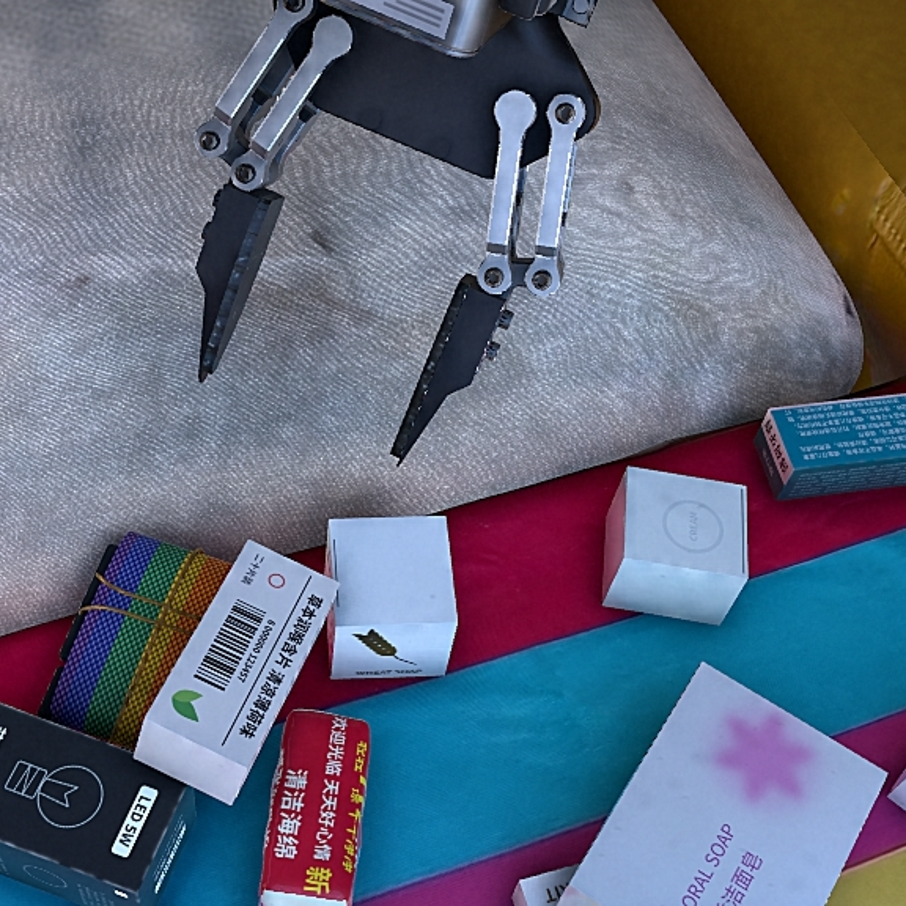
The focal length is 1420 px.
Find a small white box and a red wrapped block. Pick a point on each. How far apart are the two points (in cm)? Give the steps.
Small white box: pixel (678, 552), depth ≈ 49.2 cm
Red wrapped block: pixel (307, 799), depth ≈ 42.7 cm
Difference across the image ≈ 14.2 cm
Depth difference = 49.2 - 42.7 = 6.5 cm
Distance = √(difference across the image² + depth difference²) = √(14.2² + 6.5²) = 15.6 cm
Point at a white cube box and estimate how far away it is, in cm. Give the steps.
Pixel: (387, 582)
Edges: (387, 517), (394, 677)
Apparent span = √((394 - 387)² + (677 - 517)²) = 160 px
Actual span ≈ 5.6 cm
Depth = focal length · actual span / apparent span = 1420 · 5.6 / 160 = 49.7 cm
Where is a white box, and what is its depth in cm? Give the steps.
Pixel: (213, 746)
Edges: (179, 780), (290, 558)
Apparent span = √((290 - 179)² + (780 - 558)²) = 248 px
Actual span ≈ 7.7 cm
Depth = focal length · actual span / apparent span = 1420 · 7.7 / 248 = 44.1 cm
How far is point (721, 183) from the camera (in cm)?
62.0
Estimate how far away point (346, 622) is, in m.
0.46
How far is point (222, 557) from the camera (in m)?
0.51
